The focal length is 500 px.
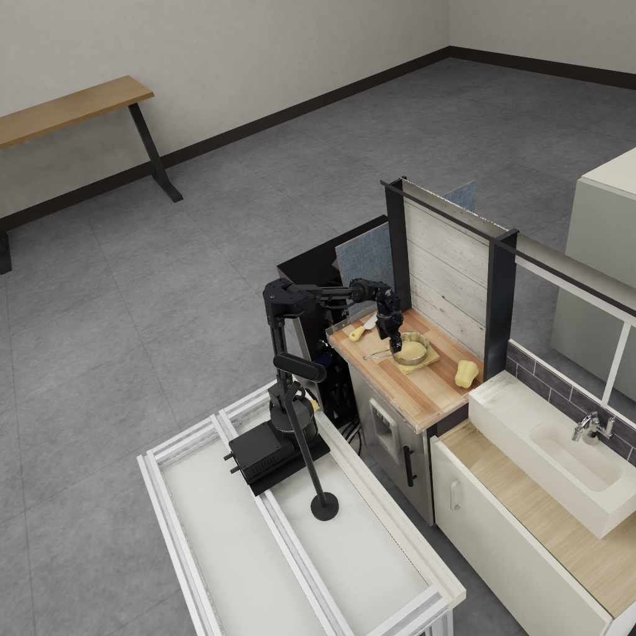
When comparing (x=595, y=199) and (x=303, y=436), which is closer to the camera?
(x=303, y=436)

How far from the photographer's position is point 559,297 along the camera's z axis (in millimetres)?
1689

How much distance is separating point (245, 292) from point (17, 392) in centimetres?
114.9

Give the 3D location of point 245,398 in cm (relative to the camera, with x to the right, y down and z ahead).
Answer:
(-18.8, 20.8, 128.0)

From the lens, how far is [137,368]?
225.8 centimetres

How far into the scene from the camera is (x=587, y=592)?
0.887m

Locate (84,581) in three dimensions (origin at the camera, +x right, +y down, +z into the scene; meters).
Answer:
(-0.731, 0.822, 1.550)

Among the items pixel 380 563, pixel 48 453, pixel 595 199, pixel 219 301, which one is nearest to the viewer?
pixel 380 563

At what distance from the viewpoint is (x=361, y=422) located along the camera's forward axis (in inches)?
62.40

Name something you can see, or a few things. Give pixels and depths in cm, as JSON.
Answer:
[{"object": "yellow pepper", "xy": [464, 381], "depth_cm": 114.9}, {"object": "white kitchen cabinet", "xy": [522, 568], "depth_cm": 105.4}, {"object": "silver pan", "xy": [402, 361], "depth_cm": 124.3}]

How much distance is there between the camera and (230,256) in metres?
2.840

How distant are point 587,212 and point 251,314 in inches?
58.72

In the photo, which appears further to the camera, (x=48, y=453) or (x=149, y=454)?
(x=48, y=453)

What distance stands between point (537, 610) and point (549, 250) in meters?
0.791

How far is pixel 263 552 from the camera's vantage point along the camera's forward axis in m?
1.009

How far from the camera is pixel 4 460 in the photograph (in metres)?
1.991

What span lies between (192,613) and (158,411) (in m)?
1.215

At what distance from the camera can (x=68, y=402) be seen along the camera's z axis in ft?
7.132
